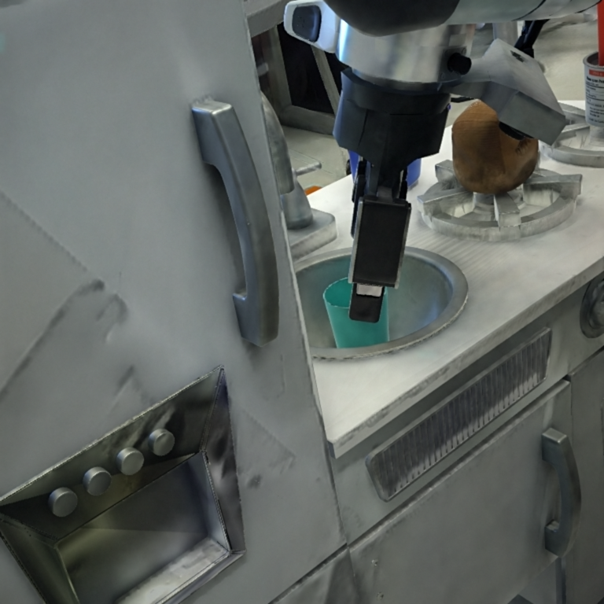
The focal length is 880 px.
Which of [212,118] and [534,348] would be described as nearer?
[212,118]

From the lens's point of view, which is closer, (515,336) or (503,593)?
(515,336)

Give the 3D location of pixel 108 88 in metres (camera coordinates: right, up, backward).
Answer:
(-0.082, 0.090, -0.373)

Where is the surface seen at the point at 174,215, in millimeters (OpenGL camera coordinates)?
(-59, 40, -413)

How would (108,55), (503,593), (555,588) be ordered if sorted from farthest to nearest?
(555,588) → (503,593) → (108,55)

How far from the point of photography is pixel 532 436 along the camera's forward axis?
26.85 inches

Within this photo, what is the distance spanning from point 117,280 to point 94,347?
0.107 ft

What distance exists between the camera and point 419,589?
0.643m

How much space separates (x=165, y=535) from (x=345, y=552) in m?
0.134

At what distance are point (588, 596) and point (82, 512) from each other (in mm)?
589

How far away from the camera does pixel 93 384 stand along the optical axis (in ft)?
1.345

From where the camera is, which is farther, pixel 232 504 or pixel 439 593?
pixel 439 593

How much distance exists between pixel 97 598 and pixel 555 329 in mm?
382

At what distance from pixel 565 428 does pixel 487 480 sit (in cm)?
9.4

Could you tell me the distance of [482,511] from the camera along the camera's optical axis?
2.188ft

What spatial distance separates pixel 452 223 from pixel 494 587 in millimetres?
297

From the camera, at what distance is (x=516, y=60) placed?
0.599 metres

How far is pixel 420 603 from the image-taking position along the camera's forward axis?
0.649 metres

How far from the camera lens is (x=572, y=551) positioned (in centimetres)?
79.1

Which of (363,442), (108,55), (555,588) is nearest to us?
(108,55)

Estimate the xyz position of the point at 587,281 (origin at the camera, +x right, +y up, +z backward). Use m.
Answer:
(0.218, 0.015, -0.675)

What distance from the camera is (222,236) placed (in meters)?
0.434

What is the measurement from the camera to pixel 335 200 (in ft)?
2.760
